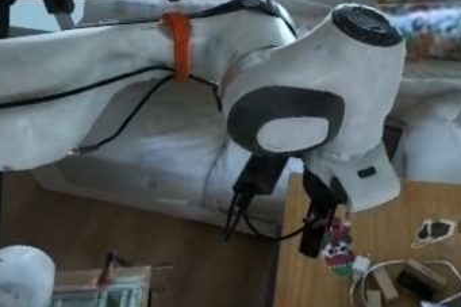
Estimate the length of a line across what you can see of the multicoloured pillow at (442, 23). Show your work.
Physical size ≈ 22.2 cm
Edge pixels: (442, 3), (442, 60)
Size in pixels = 60 − 3 = 57 px
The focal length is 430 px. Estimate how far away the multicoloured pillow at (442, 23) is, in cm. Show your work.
Depth = focal length × physical size / size in pixels = 430 × 22.2 / 57 = 167.5 cm
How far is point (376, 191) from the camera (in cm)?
46.7
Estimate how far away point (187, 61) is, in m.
0.460
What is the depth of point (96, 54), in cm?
40.0
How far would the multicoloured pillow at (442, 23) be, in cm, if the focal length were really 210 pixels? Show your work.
Depth = focal length × physical size / size in pixels = 210 × 22.2 / 57 = 81.8 cm
